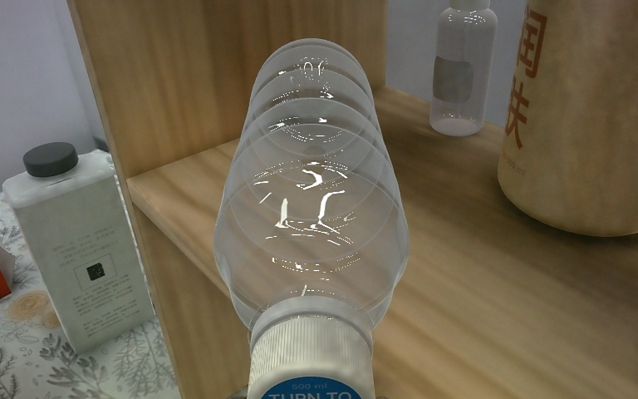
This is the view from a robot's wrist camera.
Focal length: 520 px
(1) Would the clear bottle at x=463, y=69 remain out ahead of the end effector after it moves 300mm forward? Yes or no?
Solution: no
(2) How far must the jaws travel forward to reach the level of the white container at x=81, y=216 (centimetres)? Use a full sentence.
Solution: The fingertips would draw level with the white container at x=81, y=216 after a forward move of 25.0cm.
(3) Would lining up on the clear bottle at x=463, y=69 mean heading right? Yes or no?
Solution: yes
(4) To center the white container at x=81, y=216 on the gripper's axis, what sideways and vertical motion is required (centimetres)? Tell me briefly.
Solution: The gripper should go 18.2cm to the left and 11.3cm down.
